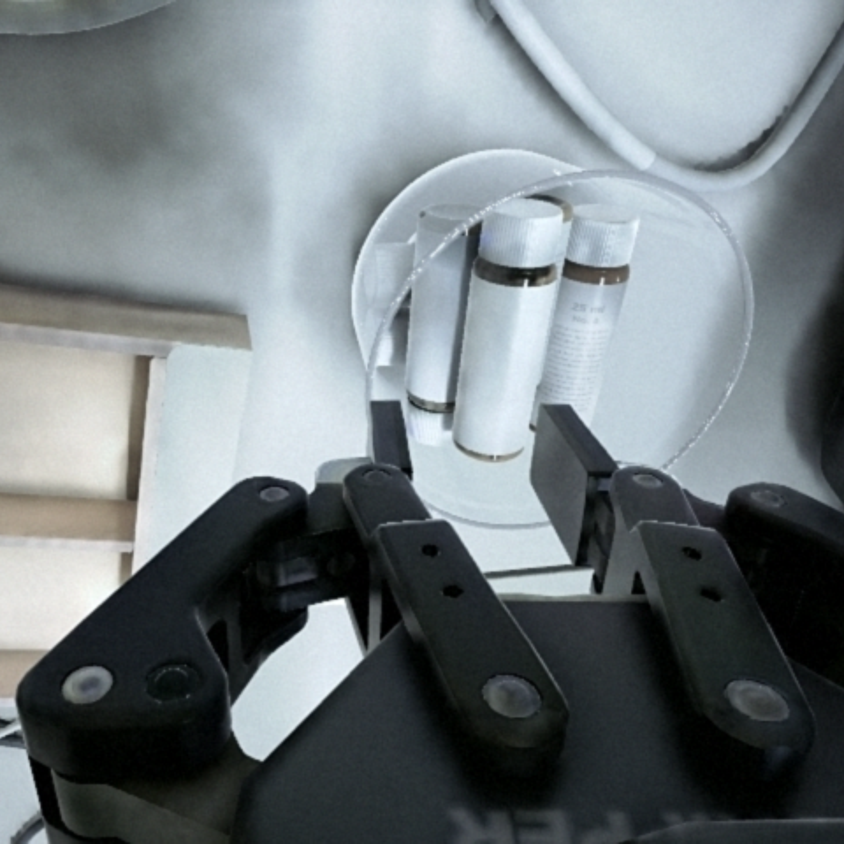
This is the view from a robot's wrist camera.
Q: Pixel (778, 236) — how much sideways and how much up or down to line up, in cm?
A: Right: 14.0 cm, then up: 2.8 cm
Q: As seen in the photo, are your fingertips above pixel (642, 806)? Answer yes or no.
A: Yes
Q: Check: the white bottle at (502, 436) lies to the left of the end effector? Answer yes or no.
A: No
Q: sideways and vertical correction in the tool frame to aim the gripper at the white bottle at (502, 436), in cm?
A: Right: 2.0 cm, then down: 1.9 cm
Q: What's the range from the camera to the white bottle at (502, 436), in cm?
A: 21.8 cm
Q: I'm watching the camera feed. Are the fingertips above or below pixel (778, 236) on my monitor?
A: Below
